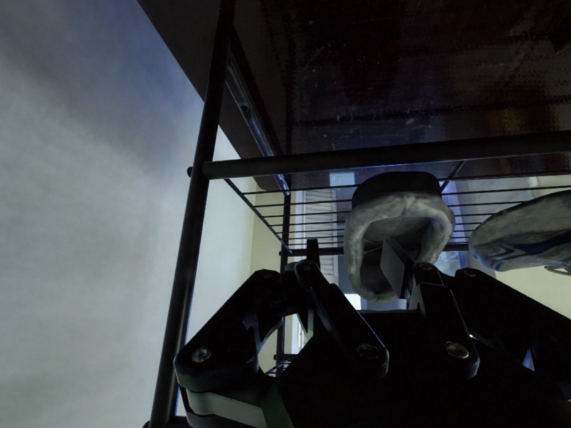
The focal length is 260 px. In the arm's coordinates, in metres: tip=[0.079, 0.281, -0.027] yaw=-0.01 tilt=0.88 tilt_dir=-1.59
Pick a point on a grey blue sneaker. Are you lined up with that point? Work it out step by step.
Grey blue sneaker: at (560, 229)
Where the gripper would land if it went straight down: (344, 169)
Error right in the picture ≈ 0.187 m
Error up in the picture ≈ -0.033 m
Picture right, in the arm's axes = (cos(yaw), sin(yaw)) = (cos(-0.01), sin(-0.01)) = (1.000, -0.010)
Picture up, in the arm's axes = (-sin(yaw), cos(yaw)) = (0.010, 1.000)
Move = error right · picture right + error up · picture up = 0.187 · (1.000, -0.010) + (-0.033) · (0.010, 1.000) = (0.187, -0.035) m
New position = tip + move = (0.079, 0.281) + (0.187, -0.035) = (0.266, 0.246) m
Distance to move = √(0.187² + (-0.035)²) = 0.190 m
Lined up (within 0.02 m)? 0.190 ≥ 0.02, so no
